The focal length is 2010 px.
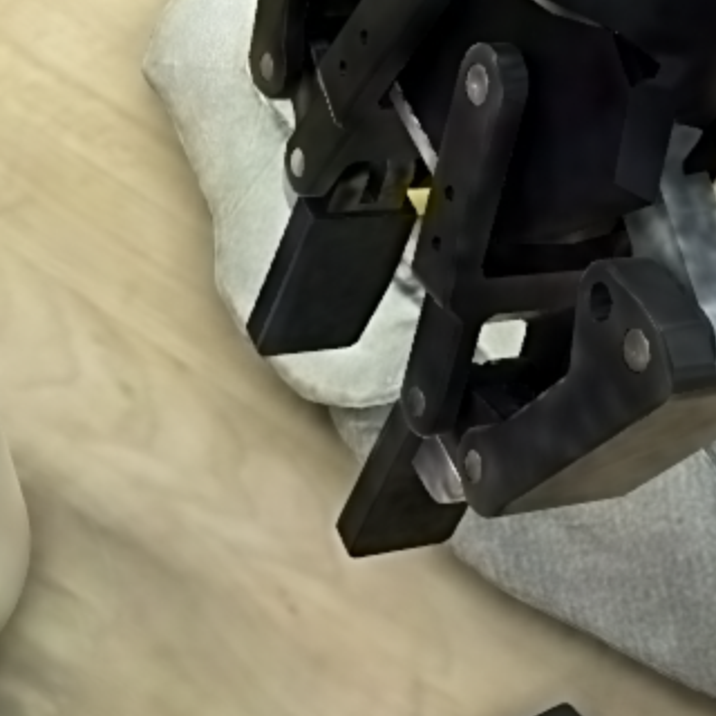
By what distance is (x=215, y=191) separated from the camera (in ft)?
2.18

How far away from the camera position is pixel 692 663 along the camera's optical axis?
0.58 metres

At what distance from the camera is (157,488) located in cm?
63.2

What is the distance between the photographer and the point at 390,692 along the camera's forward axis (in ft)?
1.98

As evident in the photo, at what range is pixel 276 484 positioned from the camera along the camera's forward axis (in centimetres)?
63.4

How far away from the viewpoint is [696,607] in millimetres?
576

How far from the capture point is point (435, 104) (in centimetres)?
31.4

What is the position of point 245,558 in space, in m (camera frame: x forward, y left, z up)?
(0.622, 0.035, -0.062)

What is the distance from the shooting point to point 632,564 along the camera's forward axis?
584mm

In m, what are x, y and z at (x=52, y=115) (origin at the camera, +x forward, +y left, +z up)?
(0.697, 0.105, 0.083)

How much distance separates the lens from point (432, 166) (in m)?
0.32

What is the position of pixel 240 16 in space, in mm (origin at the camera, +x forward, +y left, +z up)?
(669, 39, 113)
